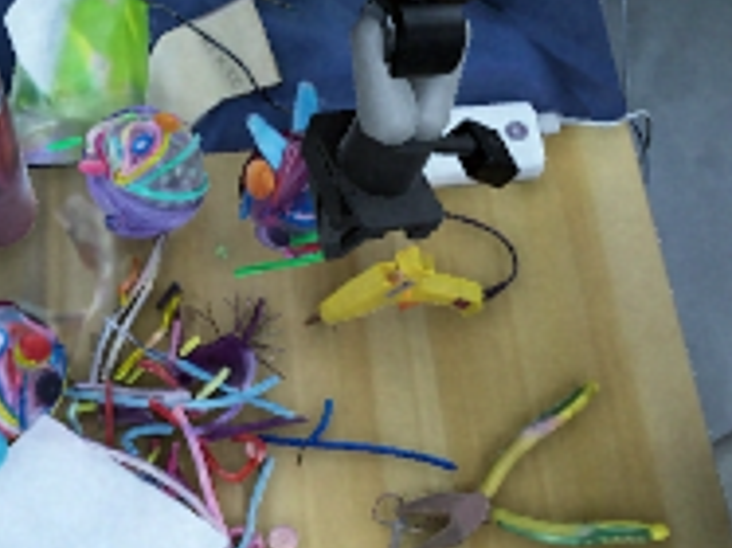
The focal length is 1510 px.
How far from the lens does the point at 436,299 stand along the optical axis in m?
1.231

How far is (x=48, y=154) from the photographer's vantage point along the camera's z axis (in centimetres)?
131.7

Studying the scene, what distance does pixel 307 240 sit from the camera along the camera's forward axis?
1.220 metres

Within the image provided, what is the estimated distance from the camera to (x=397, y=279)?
1.192 m

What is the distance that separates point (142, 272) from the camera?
50.18 inches

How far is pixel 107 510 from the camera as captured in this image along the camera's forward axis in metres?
1.140

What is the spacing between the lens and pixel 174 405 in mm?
1186

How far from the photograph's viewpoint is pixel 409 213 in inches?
39.66

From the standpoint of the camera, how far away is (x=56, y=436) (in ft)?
3.745
